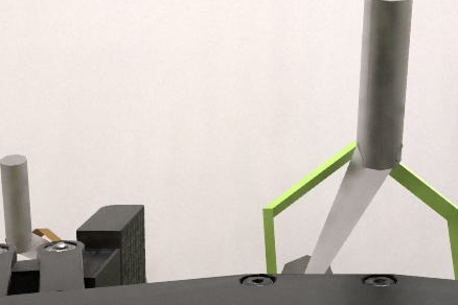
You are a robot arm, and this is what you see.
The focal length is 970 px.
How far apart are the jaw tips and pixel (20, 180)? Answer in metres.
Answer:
~0.145 m
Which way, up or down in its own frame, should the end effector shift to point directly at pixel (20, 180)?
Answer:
down
